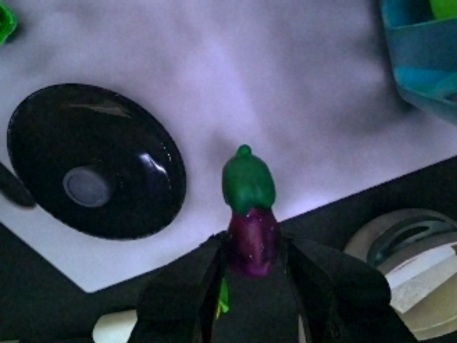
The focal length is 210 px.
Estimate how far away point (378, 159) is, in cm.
16.1
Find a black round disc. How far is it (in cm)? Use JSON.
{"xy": [115, 175], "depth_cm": 14.2}
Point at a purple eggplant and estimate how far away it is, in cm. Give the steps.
Position in the image: (261, 254)
Endpoints: (248, 145), (254, 277)
Span in pixels = sqrt((254 - 248)**2 + (277 - 145)**2) = 132 px
Real span ~ 7.6 cm
Depth = focal length * real span / span in pixels = 210 * 7.6 / 132 = 12.1 cm
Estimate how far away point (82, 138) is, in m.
0.130
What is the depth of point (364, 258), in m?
0.170
